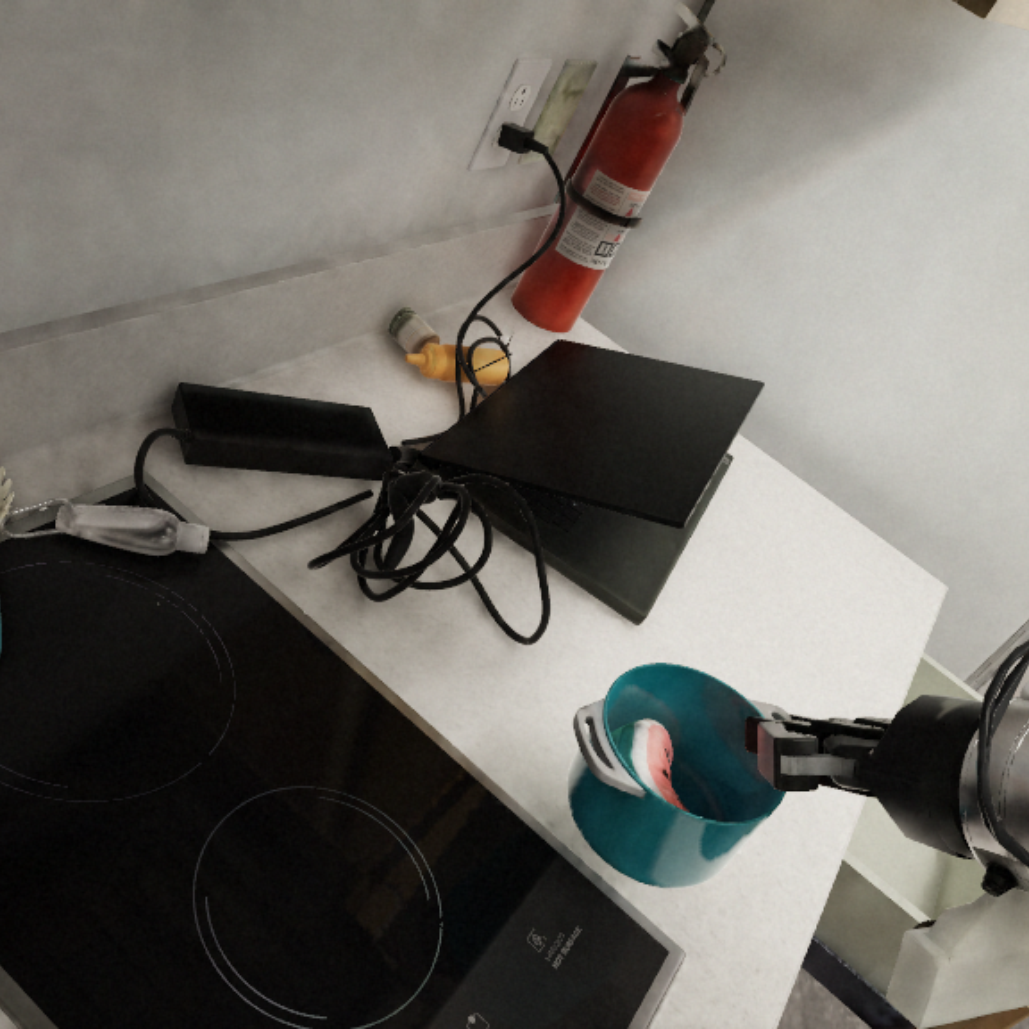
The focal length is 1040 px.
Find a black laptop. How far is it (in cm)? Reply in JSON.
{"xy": [642, 458], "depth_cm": 91.6}
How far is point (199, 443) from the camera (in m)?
0.777
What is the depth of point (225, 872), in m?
0.557
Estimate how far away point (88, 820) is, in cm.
54.6
